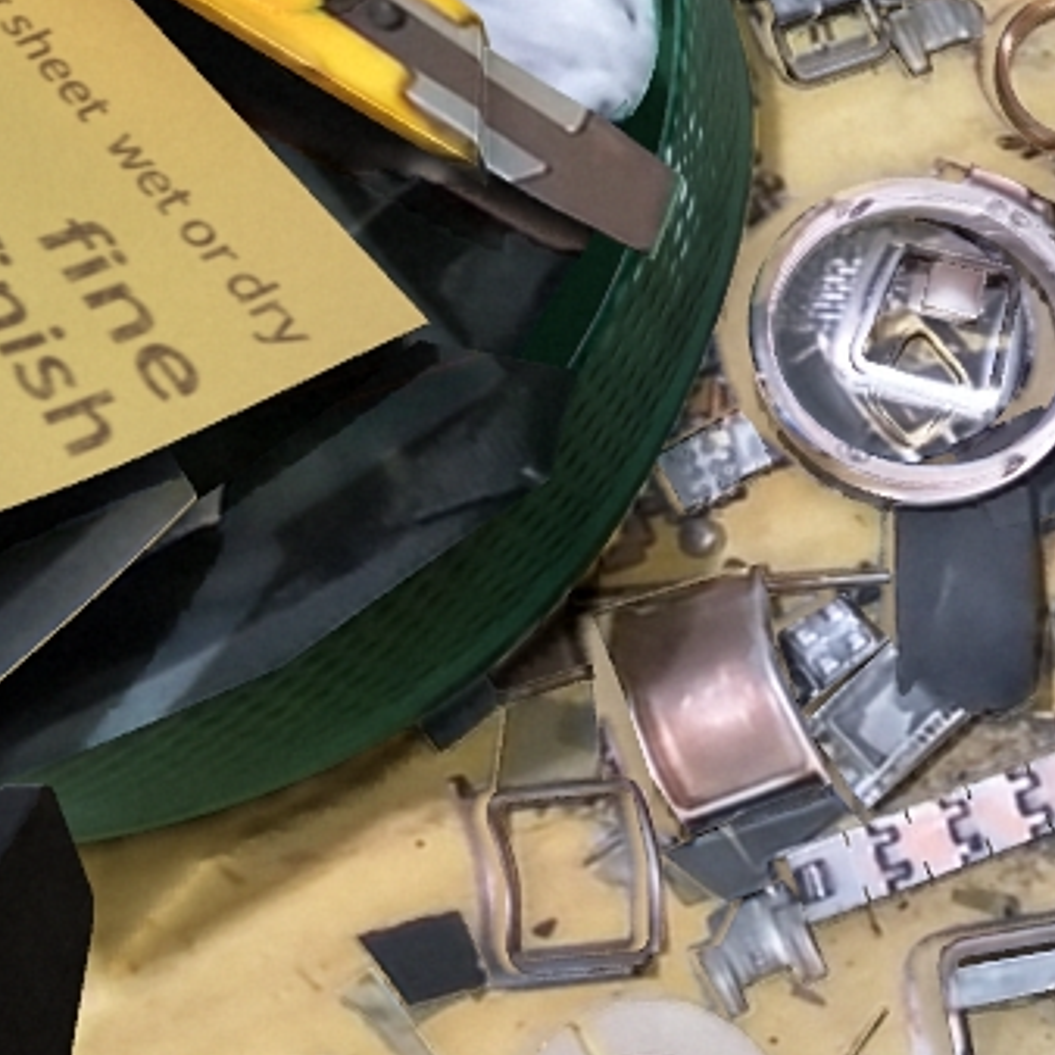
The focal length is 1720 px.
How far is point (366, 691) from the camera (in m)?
0.291
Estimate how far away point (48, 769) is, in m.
0.266
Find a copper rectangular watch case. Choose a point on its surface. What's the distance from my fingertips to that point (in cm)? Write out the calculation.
Where the fingertips would meet: pixel (770, 817), depth ≈ 10.9 cm
Copper rectangular watch case: pixel (753, 738), depth ≈ 29.9 cm
Ahead = object depth - fingertip depth = 29.9 - 10.9 = 19.0 cm
Right of the fingertips ≈ 0.6 cm
Down from the fingertips ≈ 4.3 cm
Total distance = sqrt(ahead^2 + right^2 + down^2) = sqrt(19.0^2 + 0.6^2 + 4.3^2) = 19.5 cm
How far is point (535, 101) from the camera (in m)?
0.288
